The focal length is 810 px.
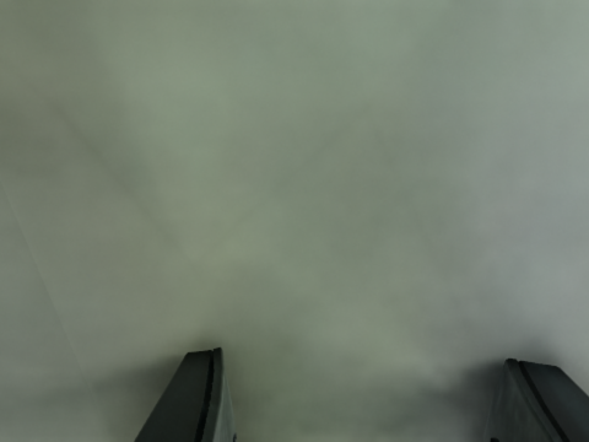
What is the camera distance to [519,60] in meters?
0.068

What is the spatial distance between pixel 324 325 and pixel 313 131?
0.026 m

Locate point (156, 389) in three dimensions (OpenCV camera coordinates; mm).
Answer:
(-17, 21, 99)

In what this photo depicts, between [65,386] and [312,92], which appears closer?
[312,92]

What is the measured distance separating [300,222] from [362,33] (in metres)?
0.024

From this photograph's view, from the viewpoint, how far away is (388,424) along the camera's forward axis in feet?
0.339

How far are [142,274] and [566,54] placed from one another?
1.95 inches

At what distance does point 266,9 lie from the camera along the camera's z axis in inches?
2.59

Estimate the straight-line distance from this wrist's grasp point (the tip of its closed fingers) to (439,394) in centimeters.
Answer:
1.1

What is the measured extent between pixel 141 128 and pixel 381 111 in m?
0.023

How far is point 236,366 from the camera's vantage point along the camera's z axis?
9.9 cm

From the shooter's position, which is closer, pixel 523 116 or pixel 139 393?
pixel 523 116

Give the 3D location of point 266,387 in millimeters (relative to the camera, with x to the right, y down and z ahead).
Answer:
(-3, 21, 101)

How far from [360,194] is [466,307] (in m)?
0.021

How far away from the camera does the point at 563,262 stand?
8.5cm

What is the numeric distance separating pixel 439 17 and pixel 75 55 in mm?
31

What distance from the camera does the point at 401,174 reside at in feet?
0.266

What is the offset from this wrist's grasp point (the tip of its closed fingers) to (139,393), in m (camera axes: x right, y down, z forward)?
(-0.027, 0.001, -0.004)

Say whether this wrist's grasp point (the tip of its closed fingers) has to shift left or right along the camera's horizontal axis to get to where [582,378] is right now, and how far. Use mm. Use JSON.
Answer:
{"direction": "right", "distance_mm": 26}

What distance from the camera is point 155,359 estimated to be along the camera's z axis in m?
0.097

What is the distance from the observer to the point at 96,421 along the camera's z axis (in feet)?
0.331

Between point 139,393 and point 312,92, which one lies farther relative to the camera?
point 139,393

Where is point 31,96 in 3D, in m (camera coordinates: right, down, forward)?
(-0.025, -0.012, 0.075)

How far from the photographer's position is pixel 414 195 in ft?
0.271
